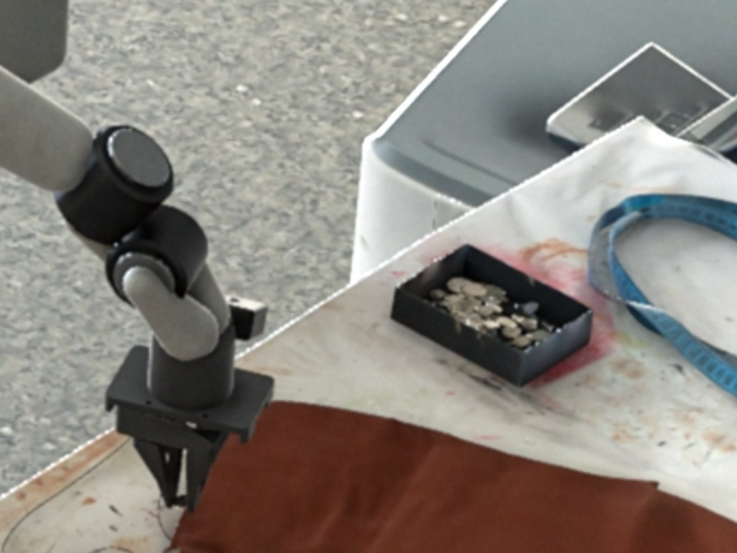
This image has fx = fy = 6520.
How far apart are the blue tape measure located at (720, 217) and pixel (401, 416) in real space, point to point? roughly 0.35 metres
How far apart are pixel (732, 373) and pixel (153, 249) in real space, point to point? roughly 0.54 metres
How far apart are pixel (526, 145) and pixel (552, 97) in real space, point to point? roughly 0.07 metres
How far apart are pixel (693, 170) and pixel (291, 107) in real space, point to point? roughly 1.56 metres
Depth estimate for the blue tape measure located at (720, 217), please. roughly 4.81 metres
